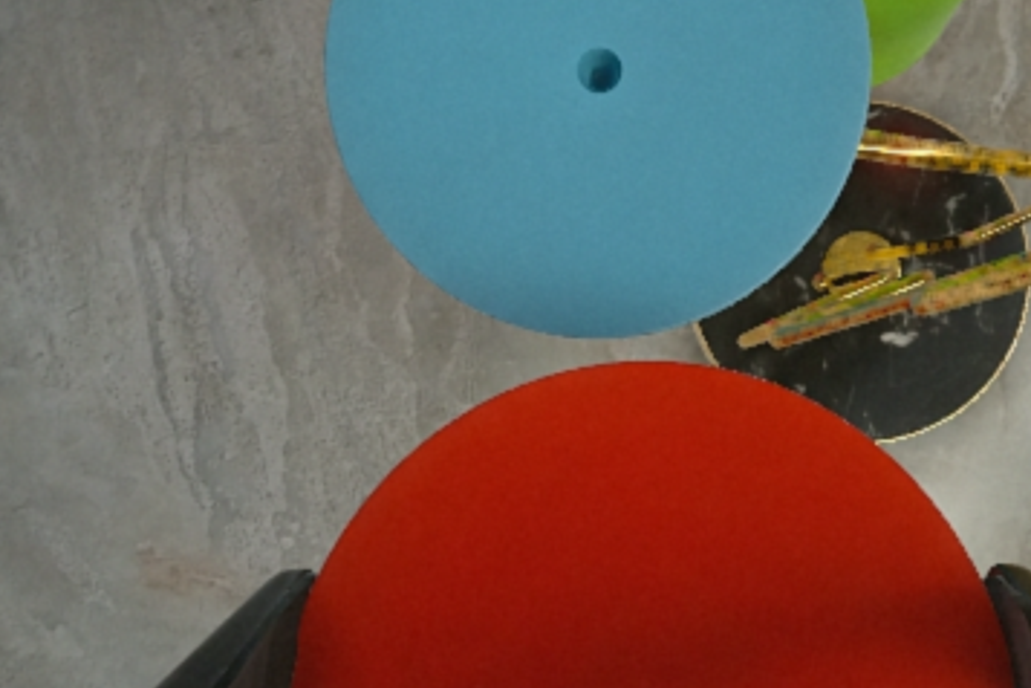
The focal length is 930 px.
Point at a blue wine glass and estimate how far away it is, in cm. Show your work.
Location: (683, 7)
Edges: (323, 63), (871, 63)
Span in pixels = 871 − 323 = 548 px
Real span ≈ 7.5 cm
Depth = focal length × real span ÷ span in pixels = 930 × 7.5 ÷ 548 = 12.7 cm
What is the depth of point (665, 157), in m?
0.130
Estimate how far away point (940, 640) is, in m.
0.096
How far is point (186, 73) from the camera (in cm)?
43.6
